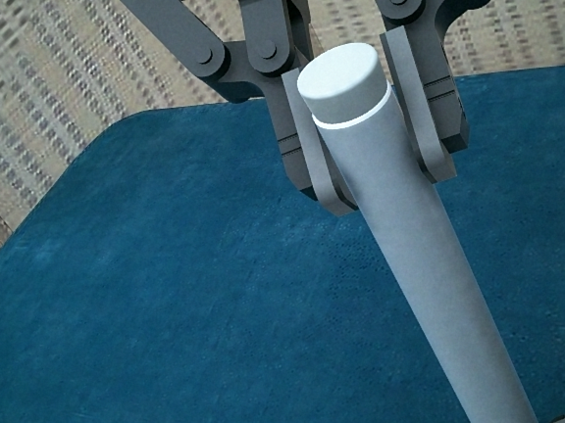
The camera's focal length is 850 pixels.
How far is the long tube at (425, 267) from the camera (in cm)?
23.3
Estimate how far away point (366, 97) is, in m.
0.199
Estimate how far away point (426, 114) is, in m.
0.210
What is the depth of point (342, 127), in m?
0.203
